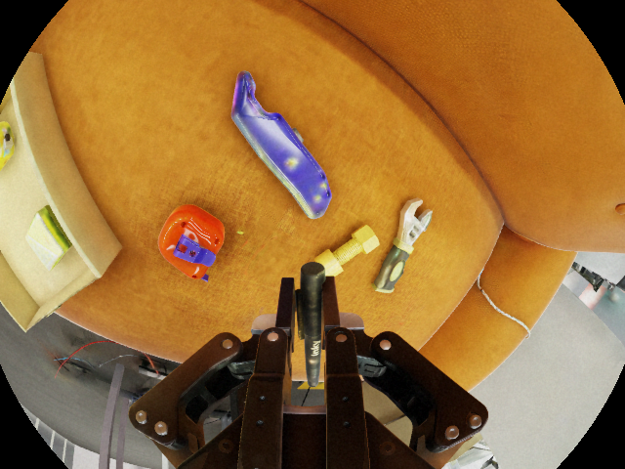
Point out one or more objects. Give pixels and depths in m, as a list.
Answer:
- blue utility knife (274,145): 0.171 m
- yellow toy bolt (345,254): 0.235 m
- black capped marker (308,308): 0.128 m
- stubby wrench (395,259): 0.265 m
- yellow toy nut (365,238): 0.230 m

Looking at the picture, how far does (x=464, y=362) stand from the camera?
402 millimetres

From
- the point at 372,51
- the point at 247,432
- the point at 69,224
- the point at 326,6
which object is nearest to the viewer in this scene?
the point at 247,432

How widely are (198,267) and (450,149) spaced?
31.5 centimetres

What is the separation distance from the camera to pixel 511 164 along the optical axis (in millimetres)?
197

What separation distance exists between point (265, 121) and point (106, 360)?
5.015ft

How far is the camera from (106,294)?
195 mm

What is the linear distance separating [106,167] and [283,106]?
0.561ft

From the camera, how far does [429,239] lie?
295 mm

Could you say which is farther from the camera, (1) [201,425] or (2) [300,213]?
(2) [300,213]

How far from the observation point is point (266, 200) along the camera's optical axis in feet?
0.683

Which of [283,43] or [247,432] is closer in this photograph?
[247,432]

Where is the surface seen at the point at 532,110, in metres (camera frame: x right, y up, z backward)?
(0.179, 0.101, -0.109)

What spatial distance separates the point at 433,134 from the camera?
0.234 meters

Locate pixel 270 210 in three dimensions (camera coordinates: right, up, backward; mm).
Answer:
(-39, 22, -214)

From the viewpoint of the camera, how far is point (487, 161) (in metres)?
0.232

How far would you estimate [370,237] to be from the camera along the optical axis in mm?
229

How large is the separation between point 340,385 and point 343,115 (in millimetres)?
208
